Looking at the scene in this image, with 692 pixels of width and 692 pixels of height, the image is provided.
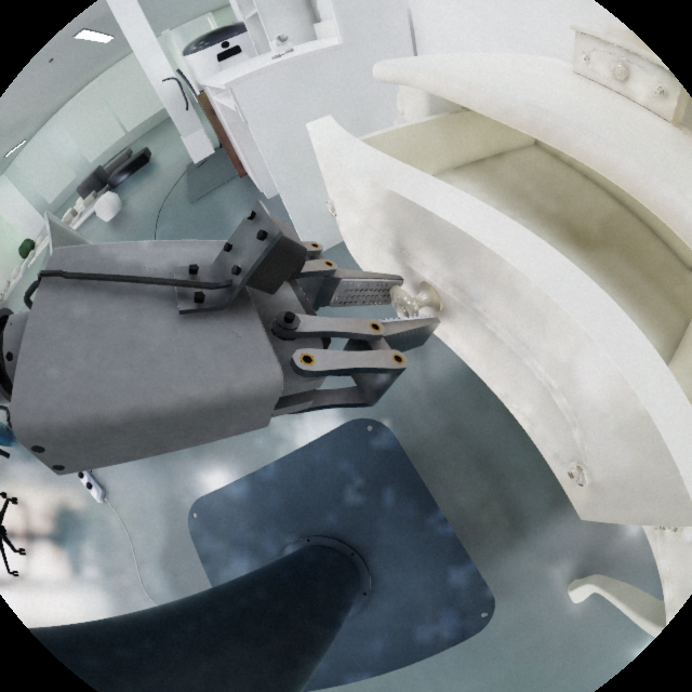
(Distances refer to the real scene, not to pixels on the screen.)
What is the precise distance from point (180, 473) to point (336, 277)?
3.311ft

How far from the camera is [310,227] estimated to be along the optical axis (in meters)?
1.027

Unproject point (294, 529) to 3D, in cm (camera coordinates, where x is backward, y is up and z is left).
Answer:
(-49.4, -36.0, 10.1)

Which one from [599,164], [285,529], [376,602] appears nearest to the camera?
[599,164]

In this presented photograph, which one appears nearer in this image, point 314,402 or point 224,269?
point 224,269

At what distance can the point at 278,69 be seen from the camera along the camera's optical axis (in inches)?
20.55

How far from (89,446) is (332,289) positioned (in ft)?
0.484

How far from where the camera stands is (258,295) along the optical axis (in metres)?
0.130

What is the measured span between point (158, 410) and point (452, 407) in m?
0.803

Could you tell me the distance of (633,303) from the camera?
7.47 inches

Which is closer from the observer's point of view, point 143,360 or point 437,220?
point 143,360

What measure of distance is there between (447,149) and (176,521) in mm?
1198

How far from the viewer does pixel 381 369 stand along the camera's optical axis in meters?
0.123

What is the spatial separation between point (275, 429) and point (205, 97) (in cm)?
180.9

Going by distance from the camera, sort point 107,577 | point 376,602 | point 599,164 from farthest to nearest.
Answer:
1. point 107,577
2. point 376,602
3. point 599,164

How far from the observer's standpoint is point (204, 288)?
9.8 centimetres

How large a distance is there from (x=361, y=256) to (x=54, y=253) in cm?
24.4

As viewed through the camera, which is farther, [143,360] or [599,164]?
[599,164]

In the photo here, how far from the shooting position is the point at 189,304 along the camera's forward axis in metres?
0.094

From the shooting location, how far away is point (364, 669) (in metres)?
0.321

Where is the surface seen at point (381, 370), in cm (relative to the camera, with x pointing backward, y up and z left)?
(-12.4, -1.0, -1.5)

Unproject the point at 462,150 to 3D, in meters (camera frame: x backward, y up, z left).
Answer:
(-0.301, 0.253, -0.151)

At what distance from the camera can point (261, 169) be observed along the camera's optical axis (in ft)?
4.198
